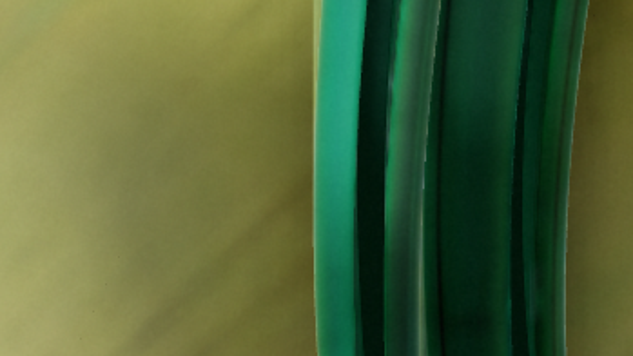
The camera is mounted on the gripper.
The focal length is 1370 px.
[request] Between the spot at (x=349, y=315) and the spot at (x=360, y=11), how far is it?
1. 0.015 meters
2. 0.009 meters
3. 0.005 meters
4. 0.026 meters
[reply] 4
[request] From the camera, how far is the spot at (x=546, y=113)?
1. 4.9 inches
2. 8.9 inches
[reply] 1
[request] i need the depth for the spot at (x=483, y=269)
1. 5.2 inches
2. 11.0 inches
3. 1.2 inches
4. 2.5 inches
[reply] 1
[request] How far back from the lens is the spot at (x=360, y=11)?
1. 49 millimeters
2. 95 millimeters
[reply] 2
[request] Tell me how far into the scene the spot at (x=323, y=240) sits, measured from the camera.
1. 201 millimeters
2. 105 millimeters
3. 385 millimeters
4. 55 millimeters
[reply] 2
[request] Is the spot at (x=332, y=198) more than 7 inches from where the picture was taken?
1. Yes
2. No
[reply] 2
